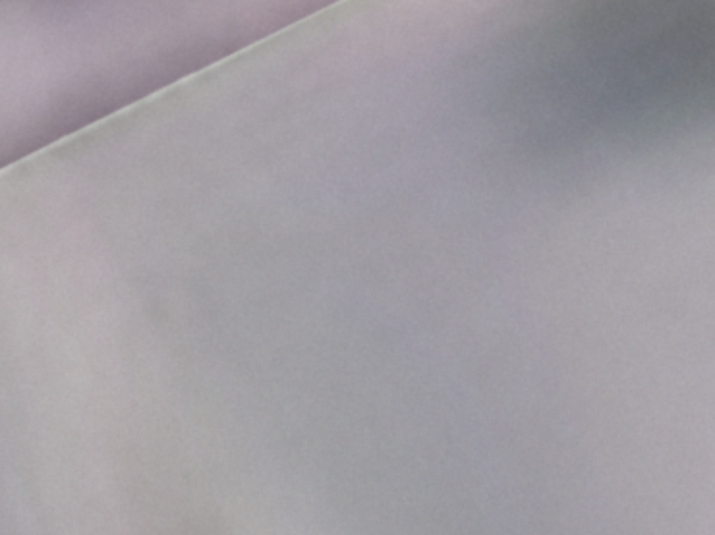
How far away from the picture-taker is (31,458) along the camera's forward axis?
159 mm

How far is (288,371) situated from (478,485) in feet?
0.08

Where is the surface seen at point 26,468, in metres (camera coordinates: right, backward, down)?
(-0.037, -0.159, 0.022)

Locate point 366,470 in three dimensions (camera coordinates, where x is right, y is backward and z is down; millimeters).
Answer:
(1, -133, 19)

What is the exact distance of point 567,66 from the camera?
17.3 cm

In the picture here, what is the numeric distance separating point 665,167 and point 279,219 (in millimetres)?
42

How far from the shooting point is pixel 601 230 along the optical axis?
145 millimetres

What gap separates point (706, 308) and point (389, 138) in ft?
0.15

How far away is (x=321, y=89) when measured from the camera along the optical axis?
0.18 metres

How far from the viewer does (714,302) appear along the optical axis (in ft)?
0.46

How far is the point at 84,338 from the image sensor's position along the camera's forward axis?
16.2 cm

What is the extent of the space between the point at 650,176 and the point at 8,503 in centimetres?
7.8

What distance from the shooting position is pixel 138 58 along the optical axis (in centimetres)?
26.4

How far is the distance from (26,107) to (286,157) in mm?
105

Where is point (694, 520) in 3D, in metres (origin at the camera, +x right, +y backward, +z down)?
(0.028, -0.123, 0.021)

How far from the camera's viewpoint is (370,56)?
7.19 inches

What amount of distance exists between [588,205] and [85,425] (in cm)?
5.7

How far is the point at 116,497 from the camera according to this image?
144 millimetres
